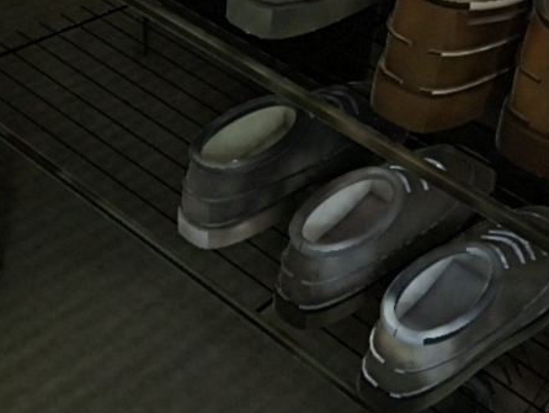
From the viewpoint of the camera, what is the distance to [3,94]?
3.432ft

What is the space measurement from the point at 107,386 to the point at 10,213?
0.237 meters

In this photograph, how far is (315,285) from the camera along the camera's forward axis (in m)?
0.651

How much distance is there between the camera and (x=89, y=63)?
1109 mm

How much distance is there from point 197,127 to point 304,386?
37.6 centimetres

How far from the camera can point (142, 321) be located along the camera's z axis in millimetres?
807

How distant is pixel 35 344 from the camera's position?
2.555 ft

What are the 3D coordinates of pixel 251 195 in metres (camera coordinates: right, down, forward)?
(-0.018, -0.009, 0.721)

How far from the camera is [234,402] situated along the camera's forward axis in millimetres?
749

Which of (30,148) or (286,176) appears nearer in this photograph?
(286,176)

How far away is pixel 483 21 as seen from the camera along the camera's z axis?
45.5cm

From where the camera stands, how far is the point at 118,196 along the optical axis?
3.051 feet

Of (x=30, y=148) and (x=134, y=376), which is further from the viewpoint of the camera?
(x=30, y=148)

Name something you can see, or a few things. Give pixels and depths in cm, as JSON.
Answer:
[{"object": "shoe rack", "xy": [298, 96], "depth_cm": 54.2}, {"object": "grey sneaker", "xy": [463, 280], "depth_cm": 70.0}]

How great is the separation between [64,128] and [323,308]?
462 millimetres

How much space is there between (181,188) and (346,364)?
277 millimetres

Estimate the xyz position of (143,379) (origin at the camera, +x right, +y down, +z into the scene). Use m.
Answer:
(-0.110, 0.145, 0.760)

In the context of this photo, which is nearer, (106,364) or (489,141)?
(106,364)
